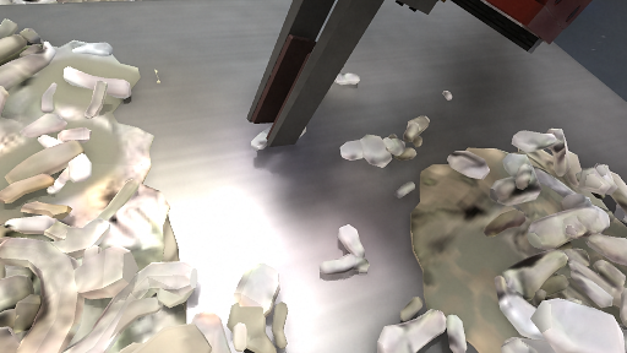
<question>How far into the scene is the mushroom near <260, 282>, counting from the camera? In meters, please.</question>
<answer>Maybe 0.147 meters.</answer>
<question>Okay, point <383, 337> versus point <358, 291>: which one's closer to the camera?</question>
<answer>That would be point <383, 337>.</answer>
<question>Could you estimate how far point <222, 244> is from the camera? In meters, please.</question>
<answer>The camera is 0.168 meters from point <222, 244>.</answer>
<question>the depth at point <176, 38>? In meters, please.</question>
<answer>0.258 meters, roughly.</answer>
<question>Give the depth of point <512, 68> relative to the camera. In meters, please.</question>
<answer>Around 0.317 meters.</answer>
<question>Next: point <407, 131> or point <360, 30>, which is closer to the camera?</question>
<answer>The closer one is point <360, 30>.</answer>
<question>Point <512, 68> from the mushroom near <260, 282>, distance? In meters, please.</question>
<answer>~0.307 meters</answer>
